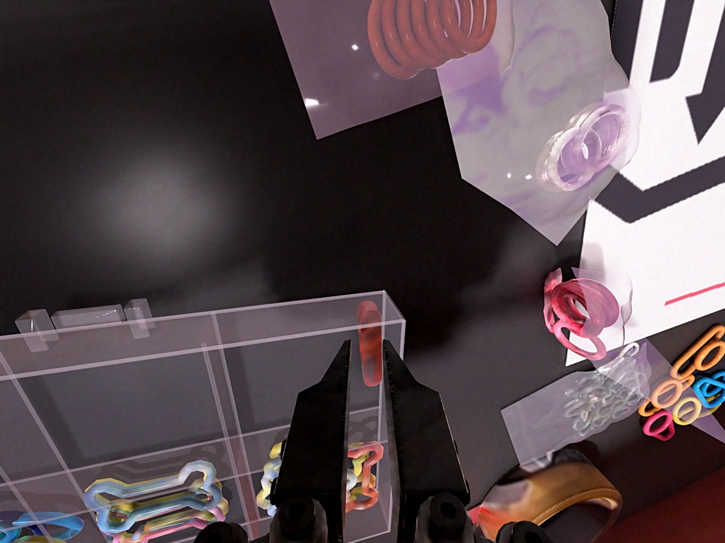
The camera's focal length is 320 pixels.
delta depth the point at 651,407 vs the hair clip near 374,334 in inches? Round it.
4
I'm trying to tell which is farther from the camera, the point at 306,219 or the point at 578,307.
point at 578,307
Depth comparison between the point at 308,228 and the point at 408,397: which is farther?
point at 308,228
Work out how far the point at 35,245 is from the camera's viewpoint. I need it in inches. Round it.
4
From the hair clip near 374,334, how far is the point at 35,245 in inches? Round it.
5
Taking 2 inches as the threshold, is the point at 478,206 beyond it from the camera?
yes
